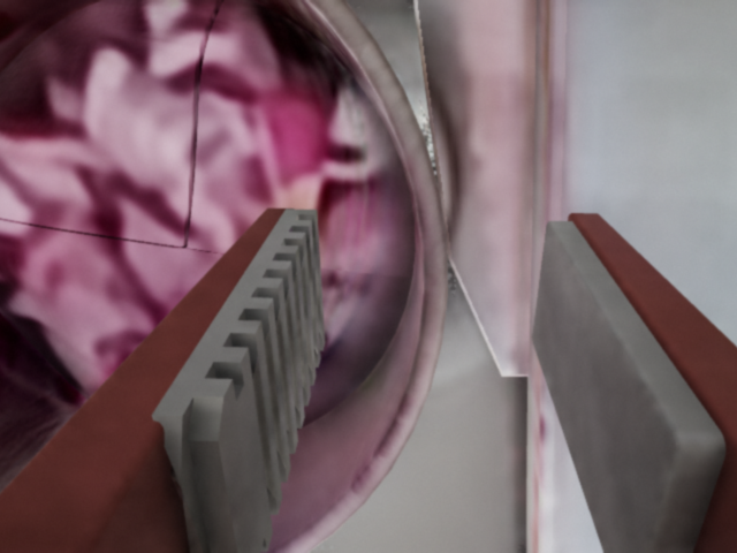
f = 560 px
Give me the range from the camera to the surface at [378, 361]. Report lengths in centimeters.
Close to 14.9 cm.
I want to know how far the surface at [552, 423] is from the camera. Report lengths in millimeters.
Depth: 156 mm.
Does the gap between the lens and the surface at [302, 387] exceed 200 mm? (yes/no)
no
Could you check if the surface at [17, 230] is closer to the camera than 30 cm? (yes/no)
yes
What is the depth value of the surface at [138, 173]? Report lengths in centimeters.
Its depth is about 12.7 cm.
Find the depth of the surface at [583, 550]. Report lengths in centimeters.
Around 16.2 cm.
